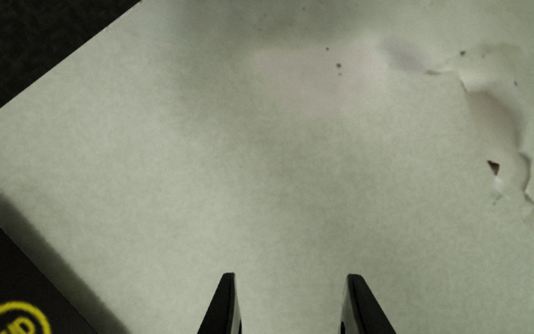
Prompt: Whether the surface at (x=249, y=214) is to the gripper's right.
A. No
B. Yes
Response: A. No

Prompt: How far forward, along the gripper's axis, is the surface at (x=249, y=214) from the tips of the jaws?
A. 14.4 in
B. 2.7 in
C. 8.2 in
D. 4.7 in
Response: D. 4.7 in

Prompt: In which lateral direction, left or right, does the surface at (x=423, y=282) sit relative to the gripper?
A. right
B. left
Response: A. right

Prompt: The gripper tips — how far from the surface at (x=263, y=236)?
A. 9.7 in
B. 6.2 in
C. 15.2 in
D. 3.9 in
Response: B. 6.2 in

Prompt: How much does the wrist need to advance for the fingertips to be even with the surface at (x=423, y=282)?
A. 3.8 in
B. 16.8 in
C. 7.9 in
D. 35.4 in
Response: A. 3.8 in

